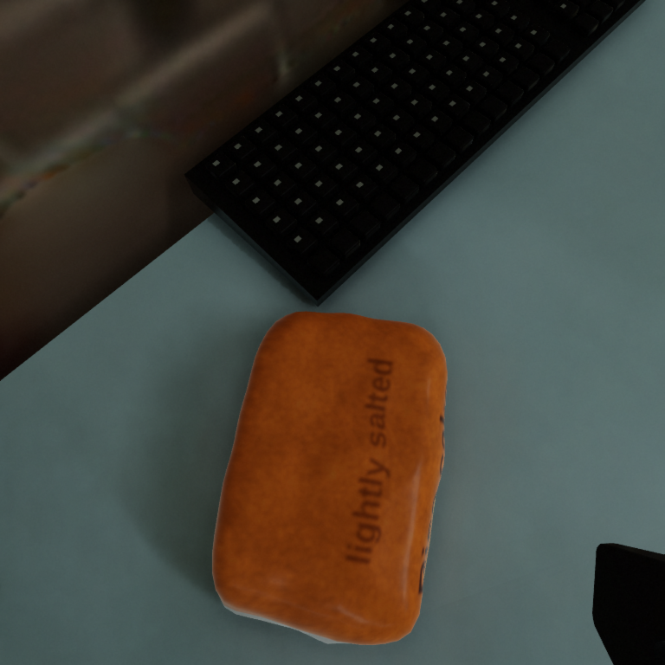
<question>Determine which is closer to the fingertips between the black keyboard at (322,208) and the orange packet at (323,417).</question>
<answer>My pick is the orange packet.</answer>
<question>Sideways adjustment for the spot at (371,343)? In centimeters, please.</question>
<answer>Close to 2.5 cm to the right.</answer>
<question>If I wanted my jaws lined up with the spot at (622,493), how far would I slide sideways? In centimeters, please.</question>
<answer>Probably 16.7 cm to the right.</answer>
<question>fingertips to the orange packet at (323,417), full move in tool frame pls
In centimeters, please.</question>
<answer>Move 0.2 cm to the right, 1.1 cm down and 13.2 cm forward.</answer>
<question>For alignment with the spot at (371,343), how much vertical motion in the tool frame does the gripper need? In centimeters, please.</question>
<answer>It's 2.0 cm up.</answer>
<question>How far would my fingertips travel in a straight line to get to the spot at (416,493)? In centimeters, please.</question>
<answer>Approximately 13.0 cm.</answer>
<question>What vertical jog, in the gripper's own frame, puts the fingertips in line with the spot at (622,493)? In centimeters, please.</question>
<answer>For the arm to point straight at the spot at (622,493), its up/down shift in gripper coordinates is 6.7 cm down.</answer>
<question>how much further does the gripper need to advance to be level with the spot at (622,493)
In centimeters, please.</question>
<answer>17.8 cm.</answer>
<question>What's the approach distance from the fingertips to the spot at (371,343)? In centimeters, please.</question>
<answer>About 14.9 cm along the axis.</answer>
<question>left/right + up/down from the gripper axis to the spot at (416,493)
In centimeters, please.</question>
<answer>The sideways and vertical offset from the gripper's axis to the spot at (416,493) is 4.2 cm to the right and 3.9 cm down.</answer>
